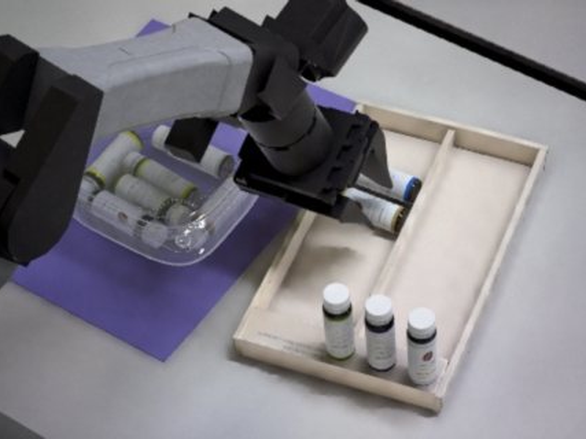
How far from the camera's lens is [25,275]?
1744mm

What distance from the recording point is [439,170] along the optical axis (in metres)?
1.773

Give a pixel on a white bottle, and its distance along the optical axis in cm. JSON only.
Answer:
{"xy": [345, 331], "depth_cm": 159.8}

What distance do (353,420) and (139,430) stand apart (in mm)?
175

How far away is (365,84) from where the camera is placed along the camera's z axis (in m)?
1.864

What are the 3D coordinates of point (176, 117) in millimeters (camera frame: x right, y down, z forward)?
(-83, -73, 1431)

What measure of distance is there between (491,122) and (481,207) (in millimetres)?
104

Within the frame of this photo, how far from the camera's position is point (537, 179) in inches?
69.07

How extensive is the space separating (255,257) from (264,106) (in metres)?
0.264

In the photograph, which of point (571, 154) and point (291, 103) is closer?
point (291, 103)

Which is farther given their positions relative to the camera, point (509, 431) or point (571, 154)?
point (571, 154)

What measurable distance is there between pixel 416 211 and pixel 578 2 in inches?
12.62

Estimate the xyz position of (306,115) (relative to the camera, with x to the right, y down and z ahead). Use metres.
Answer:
(0.011, -0.081, 1.570)

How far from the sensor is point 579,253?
1719 mm

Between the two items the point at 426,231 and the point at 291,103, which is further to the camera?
the point at 426,231

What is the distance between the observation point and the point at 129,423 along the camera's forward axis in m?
1.639

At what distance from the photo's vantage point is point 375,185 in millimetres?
1759

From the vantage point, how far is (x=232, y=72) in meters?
1.446
